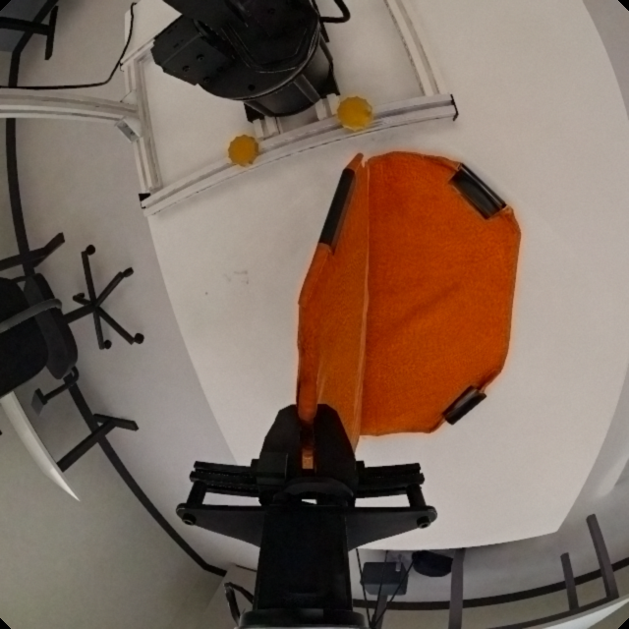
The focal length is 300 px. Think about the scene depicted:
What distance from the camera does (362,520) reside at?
0.09 metres

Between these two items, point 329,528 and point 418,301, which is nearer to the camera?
point 329,528

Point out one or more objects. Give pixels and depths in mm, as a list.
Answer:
- orange cloth [376, 275]: 265 mm

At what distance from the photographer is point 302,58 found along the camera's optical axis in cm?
12.4

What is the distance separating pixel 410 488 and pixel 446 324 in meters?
0.20

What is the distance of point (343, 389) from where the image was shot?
0.21m

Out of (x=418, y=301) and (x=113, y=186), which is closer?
(x=418, y=301)

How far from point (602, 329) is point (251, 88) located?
0.39 m

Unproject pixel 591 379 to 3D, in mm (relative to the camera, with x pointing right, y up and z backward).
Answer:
(320, -76, -238)

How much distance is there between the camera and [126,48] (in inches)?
9.38

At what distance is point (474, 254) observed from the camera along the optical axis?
24.0 centimetres

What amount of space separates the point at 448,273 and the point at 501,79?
198 millimetres

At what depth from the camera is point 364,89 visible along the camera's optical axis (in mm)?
217

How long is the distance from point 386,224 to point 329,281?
0.12m

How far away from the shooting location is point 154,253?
1241 mm

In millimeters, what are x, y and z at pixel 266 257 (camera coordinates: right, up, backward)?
(-49, 59, -301)

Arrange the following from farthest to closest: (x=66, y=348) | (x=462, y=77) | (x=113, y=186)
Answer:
1. (x=113, y=186)
2. (x=66, y=348)
3. (x=462, y=77)

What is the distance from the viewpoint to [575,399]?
0.25 meters
